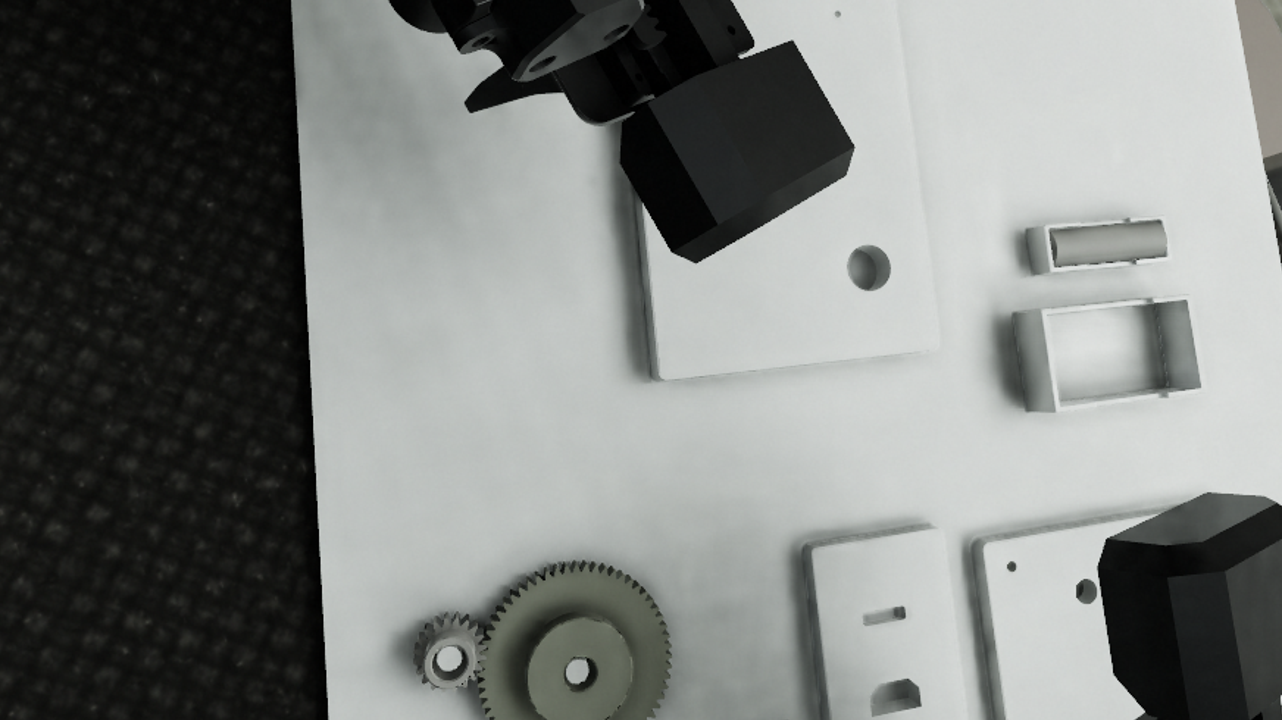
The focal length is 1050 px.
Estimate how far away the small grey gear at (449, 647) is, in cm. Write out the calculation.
Physical size: about 2.4 cm
Edges: (449, 614), (449, 688)
Size in the image = 688 - 614 = 74 px
Depth = focal length * physical size / size in the image = 1050 * 2.4 / 74 = 34.1 cm
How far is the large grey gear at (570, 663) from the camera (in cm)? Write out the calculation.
Physical size: about 6.2 cm
Edges: (480, 651), (670, 678)
Size in the image = sqrt((670 - 480)^2 + (678 - 651)^2) = 192 px
Depth = focal length * physical size / size in the image = 1050 * 6.2 / 192 = 33.9 cm
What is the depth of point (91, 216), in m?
0.339
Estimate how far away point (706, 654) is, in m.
0.359
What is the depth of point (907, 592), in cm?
37.2
